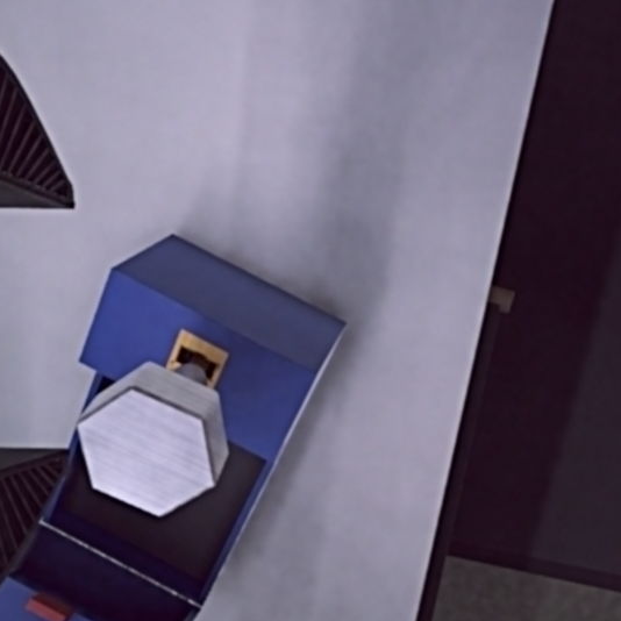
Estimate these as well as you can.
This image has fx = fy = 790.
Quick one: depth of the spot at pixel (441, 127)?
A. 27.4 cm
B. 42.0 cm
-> A
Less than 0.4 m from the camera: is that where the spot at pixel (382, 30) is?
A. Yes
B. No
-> A
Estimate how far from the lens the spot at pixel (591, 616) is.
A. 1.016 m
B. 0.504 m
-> A
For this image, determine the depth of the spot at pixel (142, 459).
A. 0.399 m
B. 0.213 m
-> B
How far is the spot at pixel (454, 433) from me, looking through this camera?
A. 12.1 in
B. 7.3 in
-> A
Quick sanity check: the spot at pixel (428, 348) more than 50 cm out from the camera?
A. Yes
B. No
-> B
